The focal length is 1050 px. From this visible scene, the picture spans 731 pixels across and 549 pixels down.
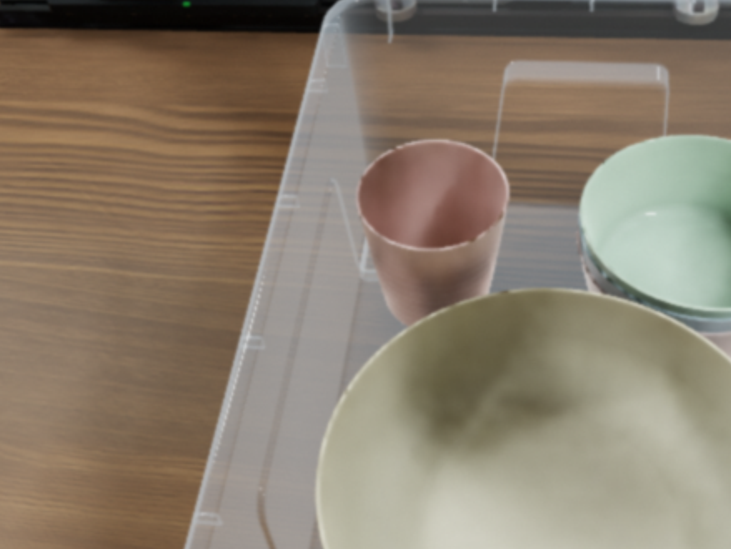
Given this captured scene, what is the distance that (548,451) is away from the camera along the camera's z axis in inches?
19.63

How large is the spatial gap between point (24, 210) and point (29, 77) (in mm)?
135

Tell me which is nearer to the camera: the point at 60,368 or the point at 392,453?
the point at 392,453

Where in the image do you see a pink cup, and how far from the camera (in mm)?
(435, 190), 571 mm

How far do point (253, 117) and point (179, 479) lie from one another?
10.83 inches

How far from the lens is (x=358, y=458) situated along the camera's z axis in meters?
0.488

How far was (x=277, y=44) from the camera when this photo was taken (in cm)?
76.1

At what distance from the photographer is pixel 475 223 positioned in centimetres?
57.4

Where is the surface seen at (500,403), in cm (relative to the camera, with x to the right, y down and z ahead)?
(6.6, 6.4, 51.8)

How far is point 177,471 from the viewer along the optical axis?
54.3 centimetres

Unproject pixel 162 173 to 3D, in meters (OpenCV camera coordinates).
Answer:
(-0.133, -0.066, 0.685)

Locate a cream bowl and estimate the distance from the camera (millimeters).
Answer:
[591,514], 477 millimeters

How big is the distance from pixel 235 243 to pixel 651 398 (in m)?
0.267

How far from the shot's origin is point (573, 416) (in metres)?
0.509

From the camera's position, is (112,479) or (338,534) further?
(112,479)

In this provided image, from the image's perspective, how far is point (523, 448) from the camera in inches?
19.72

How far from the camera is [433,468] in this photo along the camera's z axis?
49.9 centimetres

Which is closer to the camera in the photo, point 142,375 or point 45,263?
point 142,375

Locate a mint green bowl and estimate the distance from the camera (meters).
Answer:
[710,198], 0.580 meters

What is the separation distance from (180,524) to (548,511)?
0.598ft
